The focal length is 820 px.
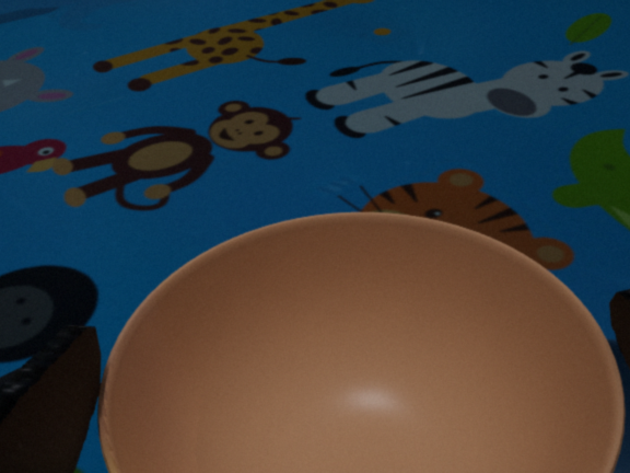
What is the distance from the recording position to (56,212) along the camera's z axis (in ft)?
1.296

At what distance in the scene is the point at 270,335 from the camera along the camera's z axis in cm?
15.9

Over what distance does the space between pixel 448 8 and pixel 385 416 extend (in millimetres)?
457

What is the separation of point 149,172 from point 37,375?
328mm

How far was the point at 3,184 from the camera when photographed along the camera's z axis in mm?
417

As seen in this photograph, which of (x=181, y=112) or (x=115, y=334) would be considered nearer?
(x=115, y=334)

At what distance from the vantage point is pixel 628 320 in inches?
4.65

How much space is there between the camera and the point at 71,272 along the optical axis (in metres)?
0.359

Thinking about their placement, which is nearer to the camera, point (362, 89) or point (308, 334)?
point (308, 334)

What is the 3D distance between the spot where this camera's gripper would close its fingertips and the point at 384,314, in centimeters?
2.5

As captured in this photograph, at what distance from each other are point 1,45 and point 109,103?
0.426 feet

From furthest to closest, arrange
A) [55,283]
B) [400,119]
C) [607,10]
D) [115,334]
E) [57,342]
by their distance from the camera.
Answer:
[607,10] > [400,119] > [55,283] > [115,334] > [57,342]

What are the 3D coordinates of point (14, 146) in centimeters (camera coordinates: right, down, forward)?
(-16.5, -5.0, 44.7)

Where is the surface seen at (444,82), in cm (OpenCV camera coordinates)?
(7.6, -9.0, 47.8)

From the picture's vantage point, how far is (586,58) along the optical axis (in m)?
0.493

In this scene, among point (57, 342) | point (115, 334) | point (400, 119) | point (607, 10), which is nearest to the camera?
point (57, 342)

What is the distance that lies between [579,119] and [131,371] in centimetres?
35.8

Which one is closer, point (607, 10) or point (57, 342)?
point (57, 342)

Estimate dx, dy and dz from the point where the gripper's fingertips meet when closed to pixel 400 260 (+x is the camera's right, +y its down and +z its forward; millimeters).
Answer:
(11, -10, 21)

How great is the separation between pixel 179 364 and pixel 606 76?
398 millimetres

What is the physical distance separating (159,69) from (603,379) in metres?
0.432

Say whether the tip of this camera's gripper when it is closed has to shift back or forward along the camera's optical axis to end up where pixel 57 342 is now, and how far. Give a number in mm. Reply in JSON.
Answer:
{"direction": "back", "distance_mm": 25}

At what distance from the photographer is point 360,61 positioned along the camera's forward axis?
50.6 centimetres

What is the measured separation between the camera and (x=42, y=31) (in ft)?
1.872

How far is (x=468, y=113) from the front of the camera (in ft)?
1.473

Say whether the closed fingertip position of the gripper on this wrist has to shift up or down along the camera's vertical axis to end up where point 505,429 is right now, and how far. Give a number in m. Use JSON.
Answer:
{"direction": "down", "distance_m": 0.019}

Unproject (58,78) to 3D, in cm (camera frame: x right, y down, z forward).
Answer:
(-16.1, -9.9, 51.1)
